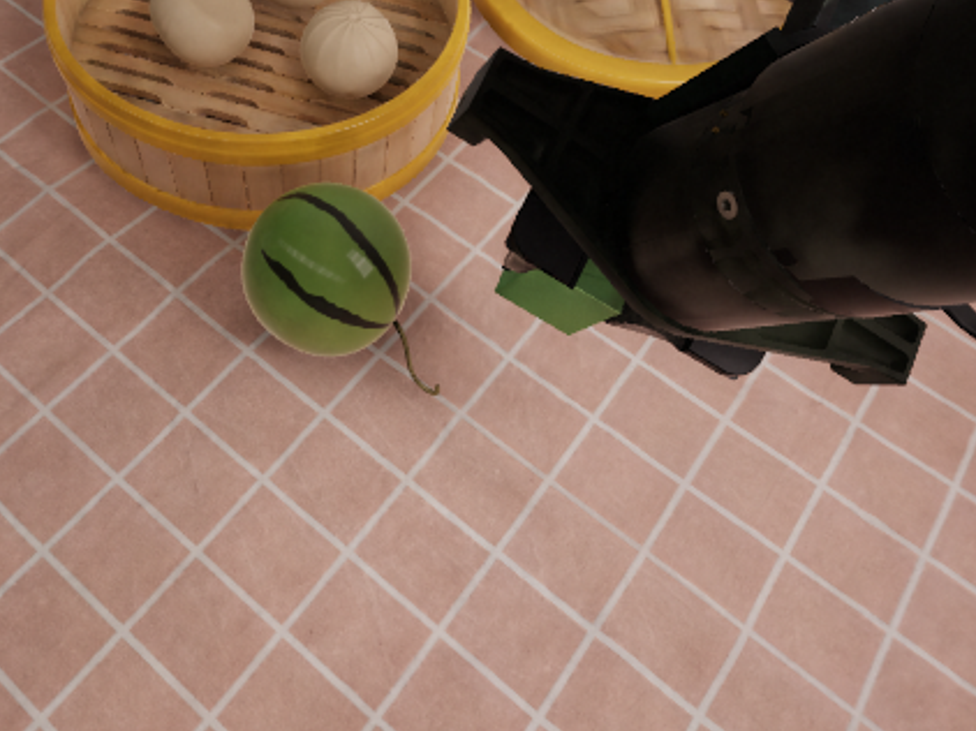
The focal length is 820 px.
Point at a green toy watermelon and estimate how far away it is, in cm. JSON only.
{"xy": [355, 246], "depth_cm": 32.9}
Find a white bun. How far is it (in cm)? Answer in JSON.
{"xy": [195, 17], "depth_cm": 40.5}
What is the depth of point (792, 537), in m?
0.35
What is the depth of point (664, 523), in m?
0.35
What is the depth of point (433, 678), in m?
0.31
